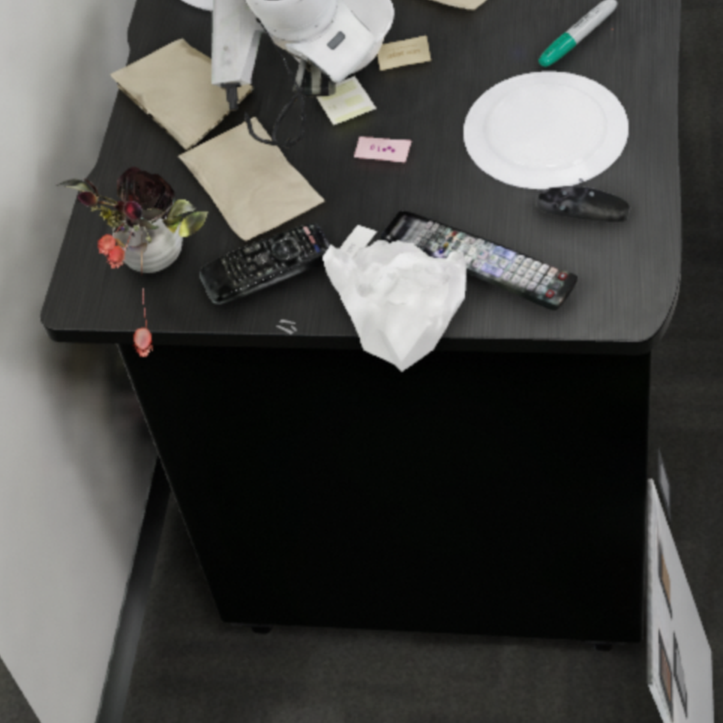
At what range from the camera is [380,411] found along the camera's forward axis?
1948mm

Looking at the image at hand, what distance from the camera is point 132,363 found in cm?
192.7

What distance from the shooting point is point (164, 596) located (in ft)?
8.506

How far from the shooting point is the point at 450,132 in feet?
6.268

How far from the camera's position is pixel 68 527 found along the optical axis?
2226mm

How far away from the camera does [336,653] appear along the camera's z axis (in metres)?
2.498

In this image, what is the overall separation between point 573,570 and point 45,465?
700 millimetres

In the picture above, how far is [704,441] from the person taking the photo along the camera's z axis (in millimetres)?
2638

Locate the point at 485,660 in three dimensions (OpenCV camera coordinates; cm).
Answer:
(18.0, 43.5, 246.2)

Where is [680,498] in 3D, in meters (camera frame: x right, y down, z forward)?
(0.491, 0.210, 2.583)

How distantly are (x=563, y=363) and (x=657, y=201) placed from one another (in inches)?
8.10

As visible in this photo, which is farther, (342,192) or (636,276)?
(342,192)

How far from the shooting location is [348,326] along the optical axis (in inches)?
69.20

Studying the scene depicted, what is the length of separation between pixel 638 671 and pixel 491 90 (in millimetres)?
933

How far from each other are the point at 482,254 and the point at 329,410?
308mm
